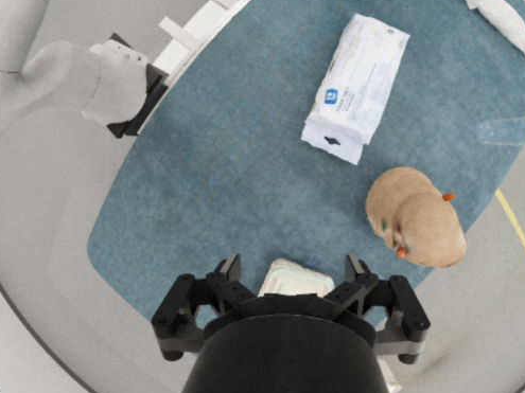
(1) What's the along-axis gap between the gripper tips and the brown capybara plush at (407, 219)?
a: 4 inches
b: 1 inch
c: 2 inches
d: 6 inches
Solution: a: 4 inches
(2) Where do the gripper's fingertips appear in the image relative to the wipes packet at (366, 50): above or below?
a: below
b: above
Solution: a: below
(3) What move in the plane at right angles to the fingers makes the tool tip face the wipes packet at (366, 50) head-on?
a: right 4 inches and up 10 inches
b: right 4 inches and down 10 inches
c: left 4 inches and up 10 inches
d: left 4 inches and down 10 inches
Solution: a: right 4 inches and up 10 inches
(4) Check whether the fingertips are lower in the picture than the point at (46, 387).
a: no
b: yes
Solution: a: no
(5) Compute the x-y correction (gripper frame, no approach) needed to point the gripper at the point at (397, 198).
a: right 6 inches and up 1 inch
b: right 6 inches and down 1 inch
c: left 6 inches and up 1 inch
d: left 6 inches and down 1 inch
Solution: a: right 6 inches and up 1 inch
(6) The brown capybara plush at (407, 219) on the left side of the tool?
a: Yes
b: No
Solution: b: No
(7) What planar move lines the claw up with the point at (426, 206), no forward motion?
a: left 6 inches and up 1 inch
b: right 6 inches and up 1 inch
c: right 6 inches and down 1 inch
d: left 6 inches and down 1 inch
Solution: b: right 6 inches and up 1 inch
